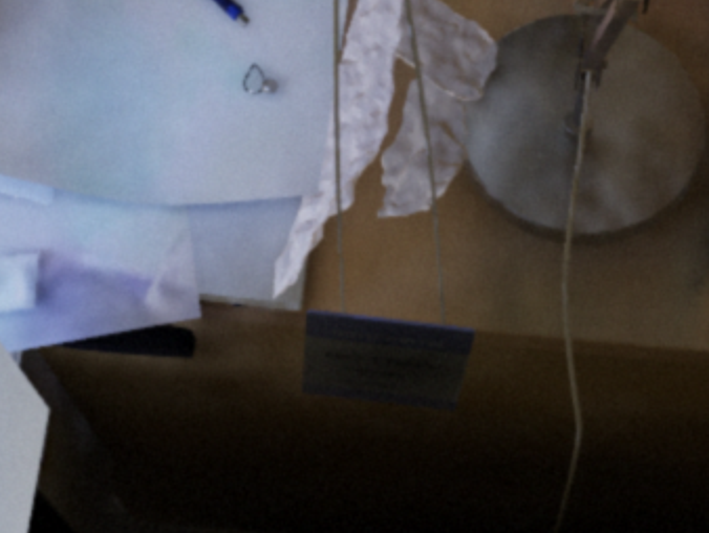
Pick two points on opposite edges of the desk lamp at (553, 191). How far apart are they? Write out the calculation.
Real size ~ 14.9 cm
Opposite edges: (478, 193), (690, 188)
Size in pixels = sqrt((690 - 478)**2 + (193 - 188)**2) = 212 px
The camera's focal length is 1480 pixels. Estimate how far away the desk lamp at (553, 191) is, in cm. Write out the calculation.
Distance from the camera = focal length * real size / size in pixels = 1480 * 14.9 / 212 = 104.0 cm
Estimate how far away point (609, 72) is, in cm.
106.3
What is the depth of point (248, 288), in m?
1.019
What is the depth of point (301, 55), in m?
1.053
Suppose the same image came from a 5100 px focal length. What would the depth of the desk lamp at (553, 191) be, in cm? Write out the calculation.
Distance from the camera = focal length * real size / size in pixels = 5100 * 14.9 / 212 = 358.4 cm
